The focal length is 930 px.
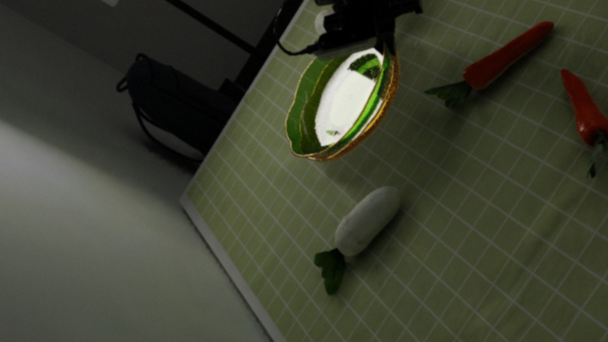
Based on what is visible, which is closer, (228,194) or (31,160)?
(31,160)

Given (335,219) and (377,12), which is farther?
(335,219)

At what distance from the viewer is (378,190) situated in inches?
52.74

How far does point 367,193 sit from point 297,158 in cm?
26.7

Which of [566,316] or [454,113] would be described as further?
[454,113]

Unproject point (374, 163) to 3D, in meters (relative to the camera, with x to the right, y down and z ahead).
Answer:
(0.112, -0.012, 1.462)

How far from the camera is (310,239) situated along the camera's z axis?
1.51 meters

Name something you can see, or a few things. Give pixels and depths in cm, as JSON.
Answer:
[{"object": "backpack", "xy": [173, 110], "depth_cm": 240.9}, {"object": "white radish", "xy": [376, 215], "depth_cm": 132.3}]

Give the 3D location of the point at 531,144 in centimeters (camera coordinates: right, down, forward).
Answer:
(29.0, -3.3, 117.8)

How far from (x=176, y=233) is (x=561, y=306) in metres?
0.96

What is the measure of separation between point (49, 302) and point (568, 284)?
603 millimetres

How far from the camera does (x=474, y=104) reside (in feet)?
4.32

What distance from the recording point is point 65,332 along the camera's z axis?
41.98 inches

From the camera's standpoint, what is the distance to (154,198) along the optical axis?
6.518ft

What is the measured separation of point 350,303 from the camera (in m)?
1.34

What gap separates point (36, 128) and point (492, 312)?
117.7cm

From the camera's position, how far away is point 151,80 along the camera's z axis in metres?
2.40

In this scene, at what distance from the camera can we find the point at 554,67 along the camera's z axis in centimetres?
121.3
